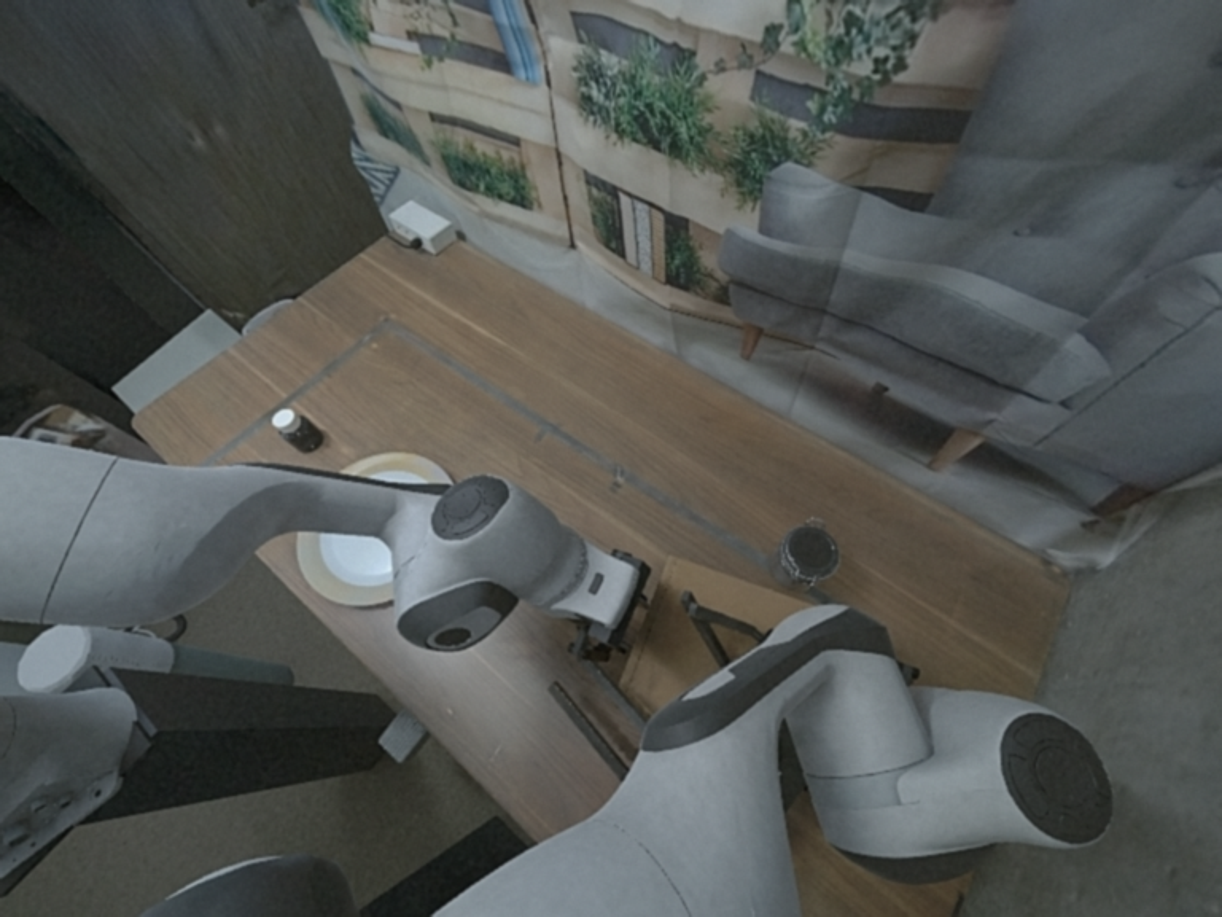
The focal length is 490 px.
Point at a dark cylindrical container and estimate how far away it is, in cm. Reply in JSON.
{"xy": [812, 562], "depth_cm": 67.6}
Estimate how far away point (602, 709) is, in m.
0.681
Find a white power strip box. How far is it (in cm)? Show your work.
Position in the image: (430, 231)
Endpoints: (394, 210), (451, 244)
Size in the image = sqrt((451 - 394)^2 + (244 - 210)^2) = 66 px
Actual size: about 15.1 cm
Depth = focal length * actual size / size in the image = 490 * 15.1 / 66 = 112.1 cm
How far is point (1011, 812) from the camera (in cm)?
29.9
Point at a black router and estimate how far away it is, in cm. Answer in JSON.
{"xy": [702, 624], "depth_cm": 55.9}
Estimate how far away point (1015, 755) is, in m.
0.309
